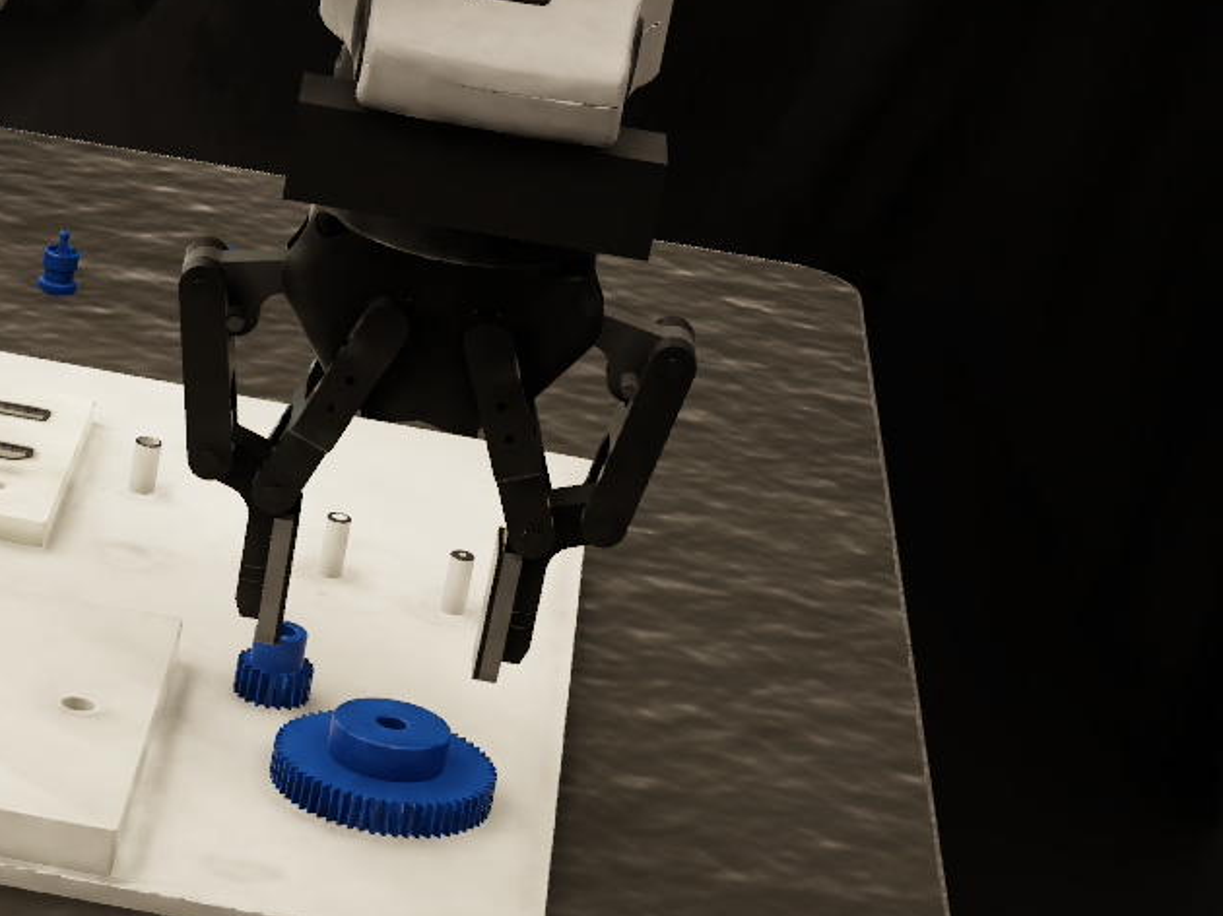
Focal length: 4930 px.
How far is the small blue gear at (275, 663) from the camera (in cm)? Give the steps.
Physical size ~ 2.2 cm
Edge pixels: (236, 657), (314, 670)
Apparent size = sqrt((314 - 236)**2 + (670 - 657)**2) = 79 px
Depth = focal length * physical size / apparent size = 4930 * 2.2 / 79 = 137.3 cm
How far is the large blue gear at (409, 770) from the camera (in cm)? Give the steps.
Physical size ~ 6.1 cm
Edge pixels: (273, 748), (494, 785)
Apparent size = sqrt((494 - 273)**2 + (785 - 748)**2) = 224 px
Depth = focal length * physical size / apparent size = 4930 * 6.1 / 224 = 134.3 cm
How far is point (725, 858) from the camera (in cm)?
135.7
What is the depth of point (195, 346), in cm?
127.9
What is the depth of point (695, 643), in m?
1.501
